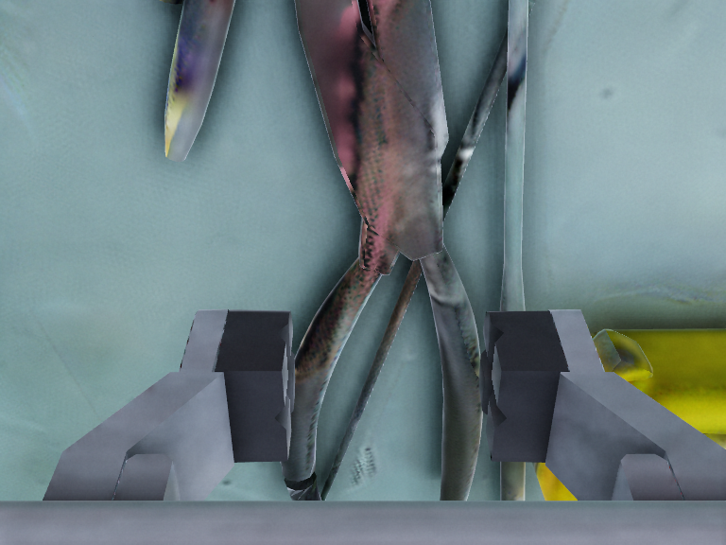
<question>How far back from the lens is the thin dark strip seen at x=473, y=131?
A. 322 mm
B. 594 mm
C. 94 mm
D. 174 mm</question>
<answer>D</answer>
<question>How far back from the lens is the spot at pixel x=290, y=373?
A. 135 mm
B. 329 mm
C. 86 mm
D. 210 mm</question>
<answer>A</answer>
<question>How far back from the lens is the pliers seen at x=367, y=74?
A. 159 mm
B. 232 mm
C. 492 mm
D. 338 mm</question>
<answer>A</answer>
